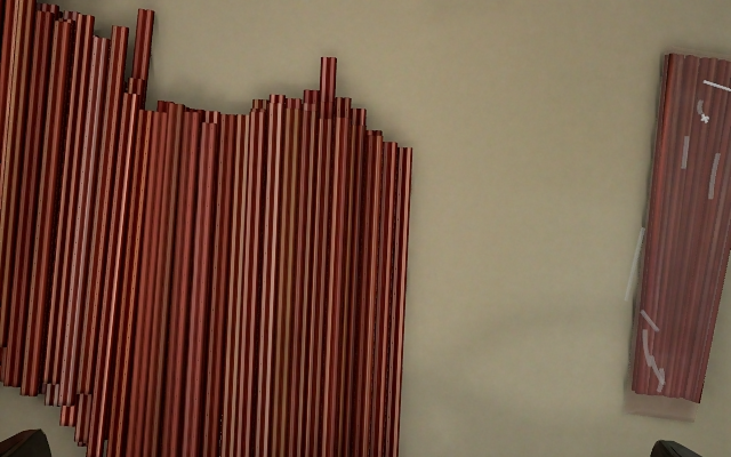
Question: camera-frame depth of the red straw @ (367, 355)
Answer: ~20.9 cm

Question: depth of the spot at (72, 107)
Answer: ~20.5 cm

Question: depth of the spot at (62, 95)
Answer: ~20.3 cm

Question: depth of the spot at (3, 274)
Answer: ~20.3 cm

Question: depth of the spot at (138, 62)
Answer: ~21.2 cm

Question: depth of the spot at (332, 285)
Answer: ~20.8 cm

